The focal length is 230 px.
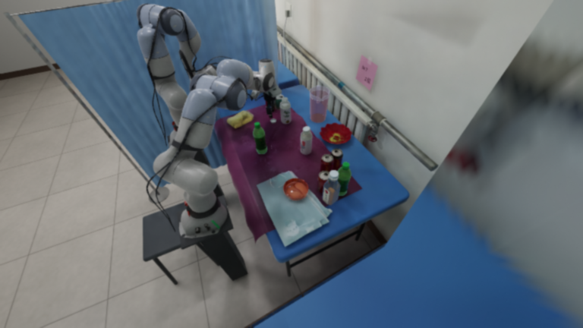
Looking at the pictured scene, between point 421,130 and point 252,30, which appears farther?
point 252,30

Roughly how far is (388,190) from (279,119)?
821 mm

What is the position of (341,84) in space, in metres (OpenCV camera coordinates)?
(0.303, -0.483, 1.392)

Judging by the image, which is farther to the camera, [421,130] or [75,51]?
[75,51]

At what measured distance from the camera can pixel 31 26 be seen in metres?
1.070

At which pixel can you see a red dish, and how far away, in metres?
[341,134], 1.429 metres

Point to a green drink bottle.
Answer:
[261,140]

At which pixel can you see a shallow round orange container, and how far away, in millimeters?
[291, 188], 1132 millimeters

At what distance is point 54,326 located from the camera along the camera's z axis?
57.05 inches

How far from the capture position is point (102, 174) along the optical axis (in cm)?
228.3

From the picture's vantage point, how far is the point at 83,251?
1.763 metres

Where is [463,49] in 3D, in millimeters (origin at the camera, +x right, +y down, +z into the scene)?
(579, -385, 769)

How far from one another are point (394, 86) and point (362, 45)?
30.0 cm

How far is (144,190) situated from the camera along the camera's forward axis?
6.995 feet

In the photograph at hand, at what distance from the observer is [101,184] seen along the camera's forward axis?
2.200 m

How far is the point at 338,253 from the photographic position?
1683 millimetres

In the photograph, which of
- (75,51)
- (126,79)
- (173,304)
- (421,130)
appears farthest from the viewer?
(173,304)

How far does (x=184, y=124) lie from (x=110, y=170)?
7.063ft

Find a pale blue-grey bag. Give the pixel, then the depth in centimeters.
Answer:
(309, 208), 107.1 centimeters

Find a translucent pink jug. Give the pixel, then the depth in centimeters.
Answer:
[316,92], 146.5 centimeters

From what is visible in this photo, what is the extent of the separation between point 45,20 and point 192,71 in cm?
65.3

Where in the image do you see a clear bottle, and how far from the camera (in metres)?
(331, 199), 1.050 metres

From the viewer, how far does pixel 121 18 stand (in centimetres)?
117.8
